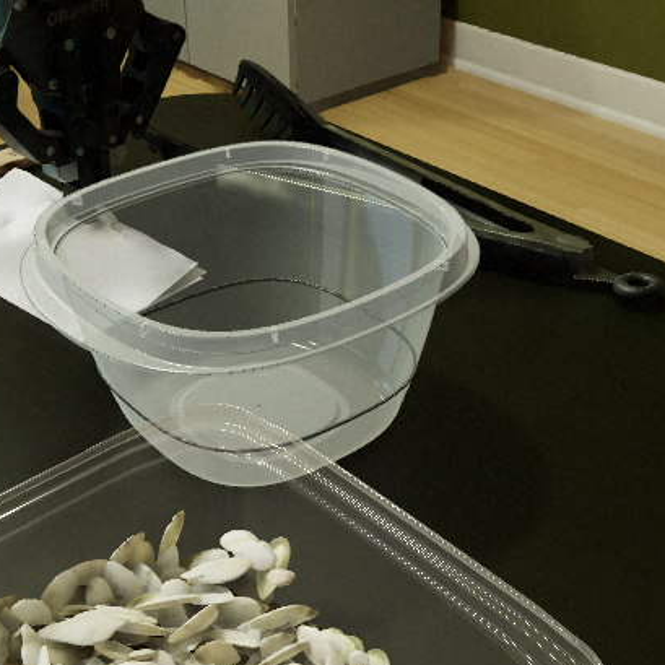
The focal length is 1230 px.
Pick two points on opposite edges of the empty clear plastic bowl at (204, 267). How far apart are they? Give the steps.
True size ≈ 15.9 cm
Edges: (26, 251), (430, 321)
Apparent size = √((430 - 26)² + (321 - 251)²) = 410 px
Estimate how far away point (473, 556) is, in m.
0.451
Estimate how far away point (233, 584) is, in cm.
41.2
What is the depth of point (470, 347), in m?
0.571
